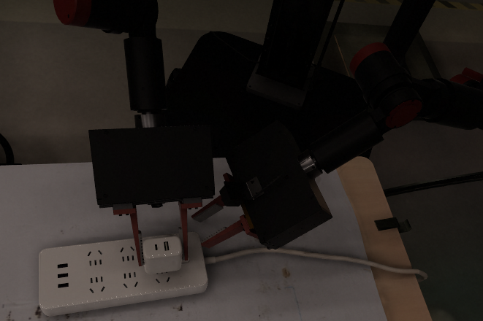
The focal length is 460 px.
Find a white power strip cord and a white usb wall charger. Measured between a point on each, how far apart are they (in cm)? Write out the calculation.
White power strip cord: pixel (230, 254), depth ≈ 68.0 cm
White usb wall charger: pixel (161, 257), depth ≈ 56.8 cm
Difference in the image plane ≈ 7.5 cm
Depth difference = 68.0 − 56.8 = 11.2 cm
Total distance = √(difference in the image plane² + depth difference²) = √(7.5² + 11.2²) = 13.5 cm
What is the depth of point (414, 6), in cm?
171.7
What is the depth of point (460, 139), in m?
1.887
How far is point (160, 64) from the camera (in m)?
0.540
